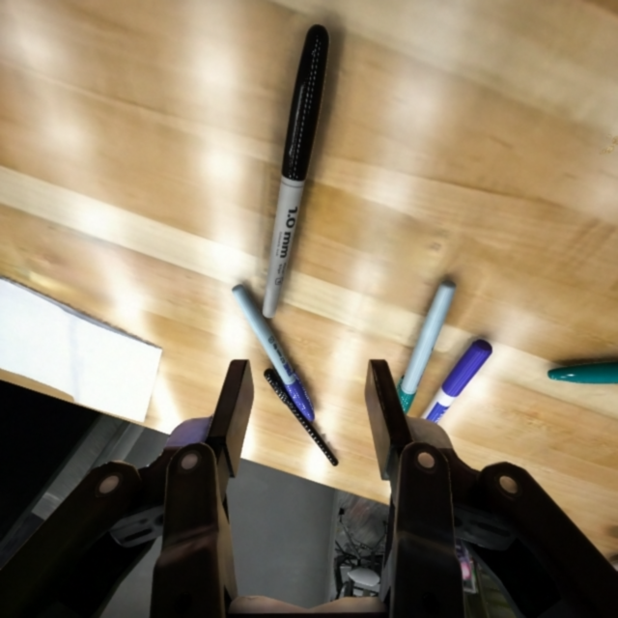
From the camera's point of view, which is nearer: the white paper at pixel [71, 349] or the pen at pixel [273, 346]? the pen
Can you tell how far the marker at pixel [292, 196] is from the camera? 0.135 metres
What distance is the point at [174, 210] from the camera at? 0.163 metres
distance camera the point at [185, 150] 0.141 metres
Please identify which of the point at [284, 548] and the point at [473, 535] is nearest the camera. the point at [473, 535]
